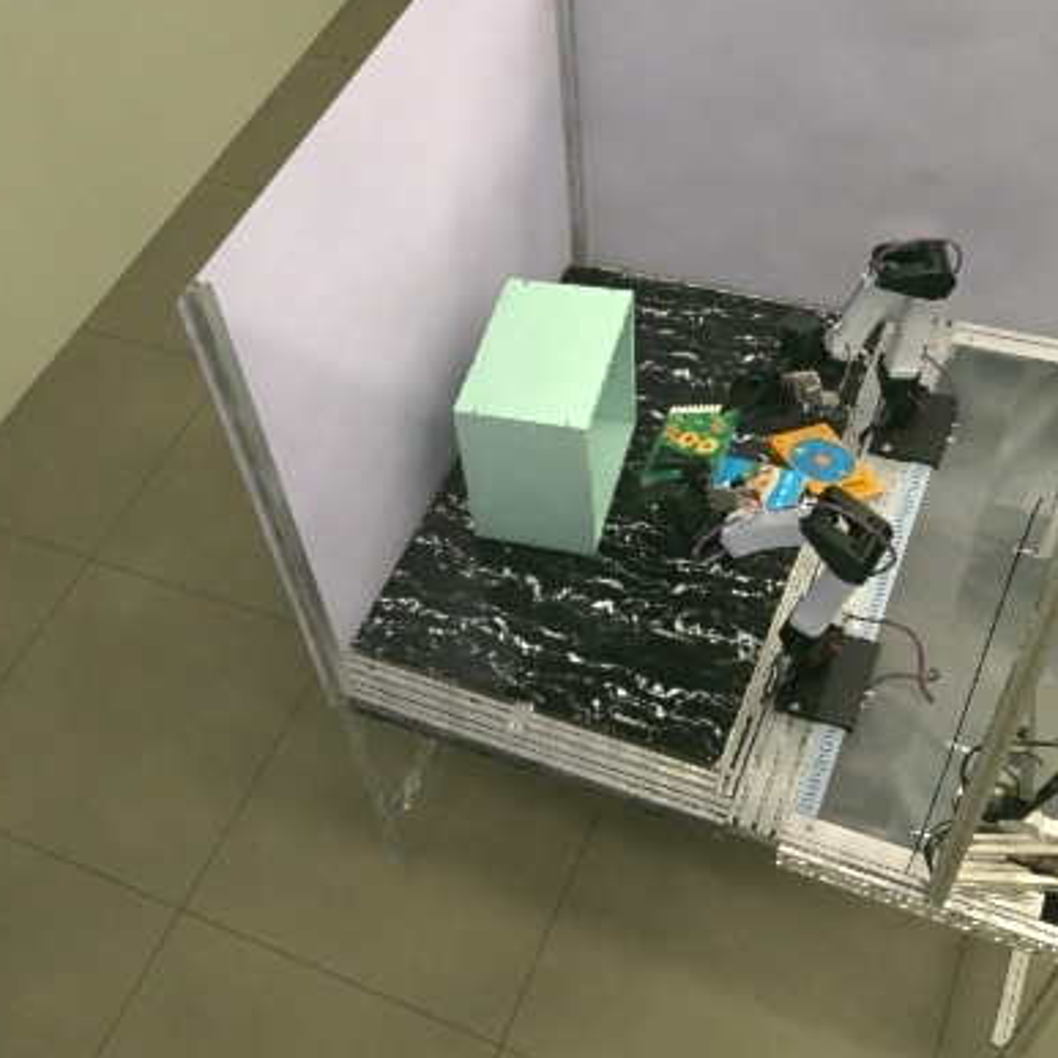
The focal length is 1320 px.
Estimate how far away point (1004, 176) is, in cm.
242.3
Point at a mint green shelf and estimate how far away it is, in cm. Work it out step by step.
Location: (529, 367)
Opposite edges: (532, 543), (558, 284)
Apparent size = sqrt((558 - 532)^2 + (543 - 284)^2) = 260 px
Real size: about 48.5 cm
Depth = focal length * real size / apparent size = 1320 * 48.5 / 260 = 246.2 cm
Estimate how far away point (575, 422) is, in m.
2.233
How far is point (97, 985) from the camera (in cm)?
294.9
